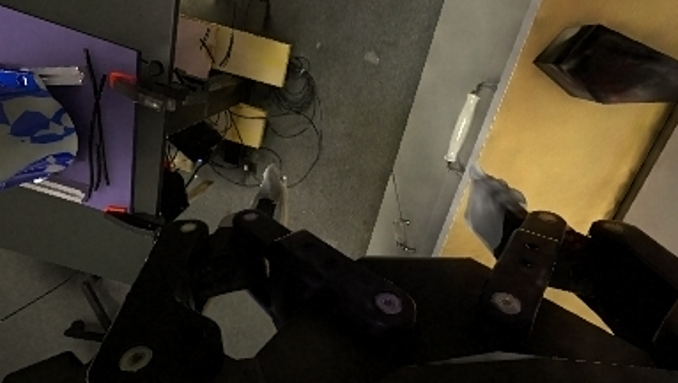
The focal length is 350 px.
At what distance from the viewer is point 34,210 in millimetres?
666

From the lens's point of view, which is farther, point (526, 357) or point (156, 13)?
point (156, 13)

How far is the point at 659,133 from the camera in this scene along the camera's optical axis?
426mm

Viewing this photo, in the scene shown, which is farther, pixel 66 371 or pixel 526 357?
pixel 66 371

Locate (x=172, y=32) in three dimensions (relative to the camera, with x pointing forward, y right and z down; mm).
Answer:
(527, -258, -242)

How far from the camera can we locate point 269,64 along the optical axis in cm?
117.1

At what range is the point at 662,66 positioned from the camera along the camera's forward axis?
0.30 meters

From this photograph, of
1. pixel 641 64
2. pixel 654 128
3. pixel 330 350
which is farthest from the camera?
pixel 654 128

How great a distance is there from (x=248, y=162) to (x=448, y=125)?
94.3 cm

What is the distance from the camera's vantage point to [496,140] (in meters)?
0.44

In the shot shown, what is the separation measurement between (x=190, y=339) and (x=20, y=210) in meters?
0.85

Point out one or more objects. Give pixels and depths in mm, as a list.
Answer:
- dark angular block (581, 59): 338 mm

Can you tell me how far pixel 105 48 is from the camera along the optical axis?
0.53 meters

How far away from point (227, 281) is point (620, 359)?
0.10m

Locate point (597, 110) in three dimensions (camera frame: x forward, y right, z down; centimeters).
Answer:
(42.1, 29.4, -9.3)

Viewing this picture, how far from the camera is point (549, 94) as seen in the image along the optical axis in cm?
41.8

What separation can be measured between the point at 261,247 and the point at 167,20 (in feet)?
1.82

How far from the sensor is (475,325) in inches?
3.12
